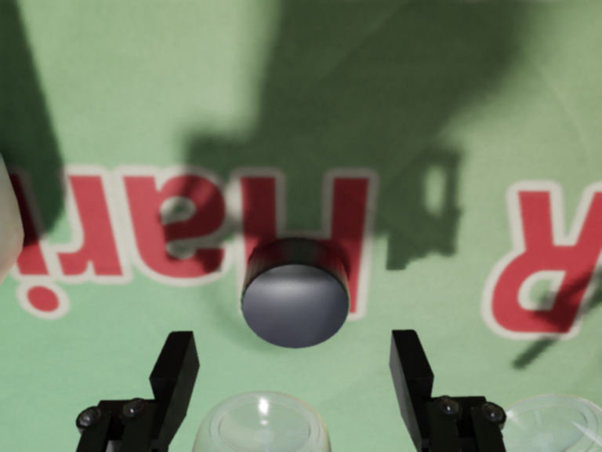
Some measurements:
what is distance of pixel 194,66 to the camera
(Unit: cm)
13.1 cm.
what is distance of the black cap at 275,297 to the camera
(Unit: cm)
15.0 cm.
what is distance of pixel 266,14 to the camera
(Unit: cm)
12.4 cm.
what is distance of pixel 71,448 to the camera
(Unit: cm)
21.7 cm.
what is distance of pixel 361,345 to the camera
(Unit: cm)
18.5 cm.
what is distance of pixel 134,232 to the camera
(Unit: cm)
15.8 cm.
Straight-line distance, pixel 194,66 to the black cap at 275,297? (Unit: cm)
8.1 cm.
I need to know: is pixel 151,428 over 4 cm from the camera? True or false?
True.
